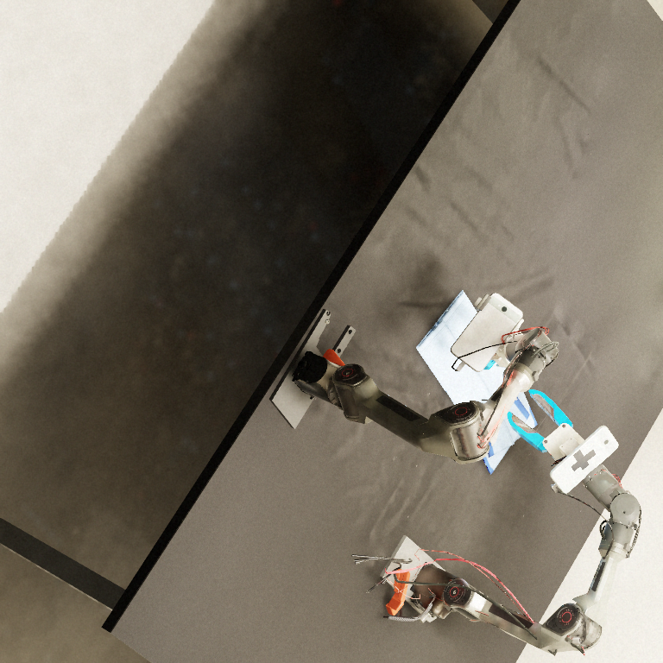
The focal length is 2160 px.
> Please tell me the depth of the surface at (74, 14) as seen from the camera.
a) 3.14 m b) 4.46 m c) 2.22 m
b
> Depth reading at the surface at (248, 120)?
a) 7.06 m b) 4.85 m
b
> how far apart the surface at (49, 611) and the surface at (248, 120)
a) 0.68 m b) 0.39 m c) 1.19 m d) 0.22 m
c
